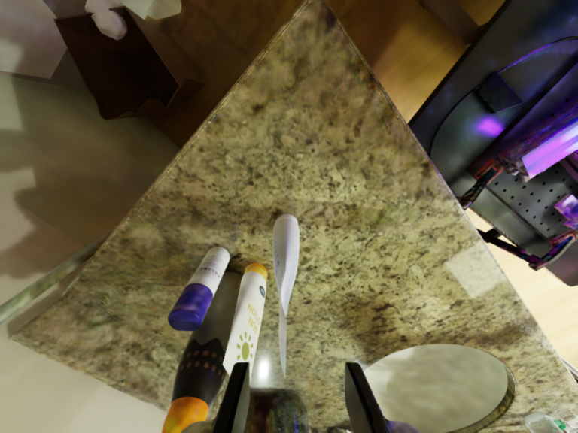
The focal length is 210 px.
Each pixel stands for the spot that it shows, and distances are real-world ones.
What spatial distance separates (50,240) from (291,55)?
530 mm

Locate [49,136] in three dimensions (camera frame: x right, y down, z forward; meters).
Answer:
(-0.619, -0.207, 0.540)

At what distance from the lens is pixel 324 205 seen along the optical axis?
0.297 meters

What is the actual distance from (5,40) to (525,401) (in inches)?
59.88

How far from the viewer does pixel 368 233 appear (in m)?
0.315

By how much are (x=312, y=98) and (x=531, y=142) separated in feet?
1.241

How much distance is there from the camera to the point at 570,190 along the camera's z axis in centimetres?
40.1

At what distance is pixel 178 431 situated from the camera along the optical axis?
166mm

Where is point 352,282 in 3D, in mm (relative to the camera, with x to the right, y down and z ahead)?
(107, 110, 350)

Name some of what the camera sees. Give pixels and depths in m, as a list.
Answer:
- power adapter (503,94): 0.342 m
- white tube (251,318): 0.243 m
- bottle (211,264): 0.277 m

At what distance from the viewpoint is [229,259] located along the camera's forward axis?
32.1 centimetres

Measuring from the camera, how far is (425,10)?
2.858 ft

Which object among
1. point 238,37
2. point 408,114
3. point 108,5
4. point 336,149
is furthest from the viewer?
point 408,114

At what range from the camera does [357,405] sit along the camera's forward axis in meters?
0.086

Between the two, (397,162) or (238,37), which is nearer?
(397,162)

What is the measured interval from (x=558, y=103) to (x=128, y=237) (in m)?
0.717

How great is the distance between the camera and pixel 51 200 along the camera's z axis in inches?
17.39

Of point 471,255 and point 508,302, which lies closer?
point 471,255
